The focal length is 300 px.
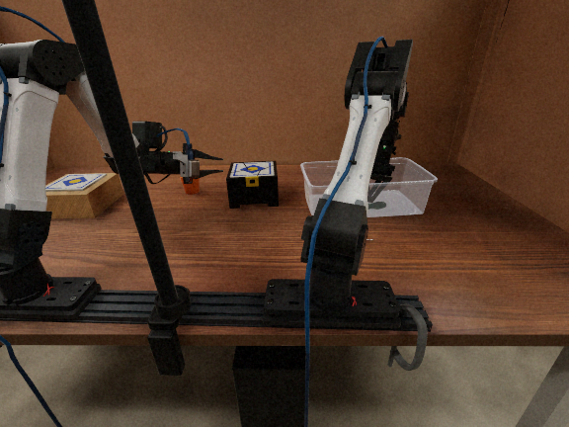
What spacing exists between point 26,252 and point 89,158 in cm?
88.5

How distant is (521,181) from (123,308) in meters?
0.997

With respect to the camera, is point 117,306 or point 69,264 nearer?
point 117,306

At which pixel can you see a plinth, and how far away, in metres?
(244, 186), 0.804 metres

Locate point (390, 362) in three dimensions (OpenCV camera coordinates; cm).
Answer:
(18.4, 25.7, 52.2)

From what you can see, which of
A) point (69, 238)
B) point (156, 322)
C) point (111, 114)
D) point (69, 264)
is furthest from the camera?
point (69, 238)

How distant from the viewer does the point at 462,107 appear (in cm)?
104.1

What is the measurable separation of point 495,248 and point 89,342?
78.5 cm

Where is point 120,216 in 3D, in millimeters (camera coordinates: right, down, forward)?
(-451, 9, 803)

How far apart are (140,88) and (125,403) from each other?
1153 mm

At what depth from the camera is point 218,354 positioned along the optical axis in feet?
4.144

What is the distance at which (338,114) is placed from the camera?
1067 mm

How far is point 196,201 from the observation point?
0.883 meters

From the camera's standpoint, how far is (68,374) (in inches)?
46.79

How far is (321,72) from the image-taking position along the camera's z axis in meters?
1.007

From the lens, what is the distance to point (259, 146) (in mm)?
1137

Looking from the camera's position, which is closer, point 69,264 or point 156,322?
point 156,322

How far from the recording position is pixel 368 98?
1.585 feet
